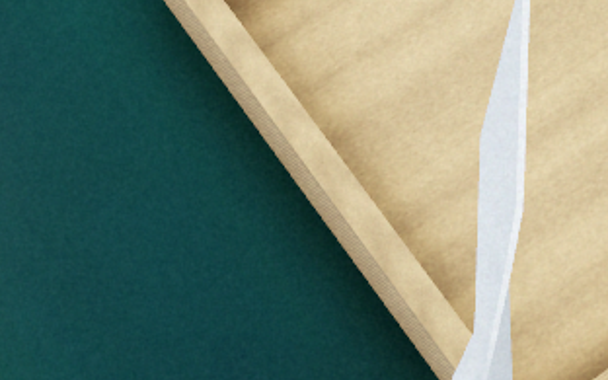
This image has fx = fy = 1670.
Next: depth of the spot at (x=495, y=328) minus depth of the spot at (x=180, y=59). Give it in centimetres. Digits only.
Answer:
-25.2
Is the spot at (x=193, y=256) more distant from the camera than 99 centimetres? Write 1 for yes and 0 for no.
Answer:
0
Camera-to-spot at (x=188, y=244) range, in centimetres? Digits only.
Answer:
42.6
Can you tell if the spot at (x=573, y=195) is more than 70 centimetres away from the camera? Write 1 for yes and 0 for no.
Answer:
0
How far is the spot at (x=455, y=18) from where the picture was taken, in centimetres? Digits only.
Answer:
43.7
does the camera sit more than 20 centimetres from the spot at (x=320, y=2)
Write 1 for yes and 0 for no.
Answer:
1
